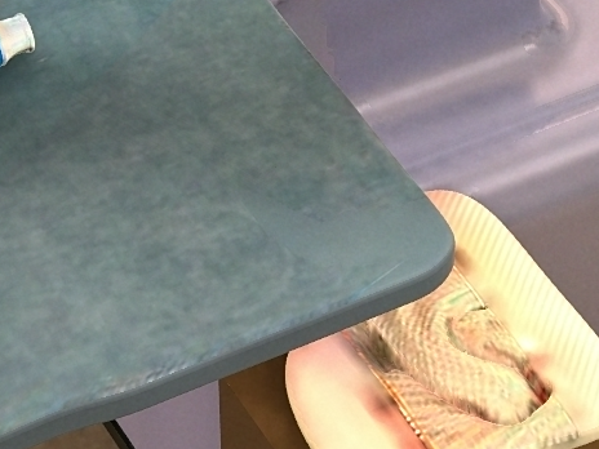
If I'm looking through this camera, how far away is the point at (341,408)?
7.9 ft
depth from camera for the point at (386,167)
7.1 ft
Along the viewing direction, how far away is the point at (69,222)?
7.0 ft
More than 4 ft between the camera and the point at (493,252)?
yes
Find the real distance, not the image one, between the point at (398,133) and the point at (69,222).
2.2 ft
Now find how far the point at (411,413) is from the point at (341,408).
0.2 ft
